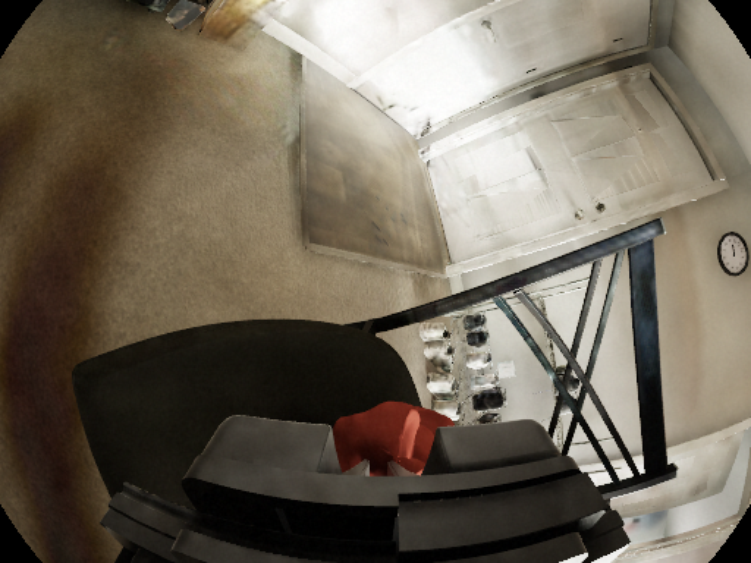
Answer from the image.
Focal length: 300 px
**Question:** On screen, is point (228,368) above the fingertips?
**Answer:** Yes.

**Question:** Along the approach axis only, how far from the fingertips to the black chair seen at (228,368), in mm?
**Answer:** 101 millimetres.

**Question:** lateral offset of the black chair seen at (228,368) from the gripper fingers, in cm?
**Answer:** 13.4 centimetres left.

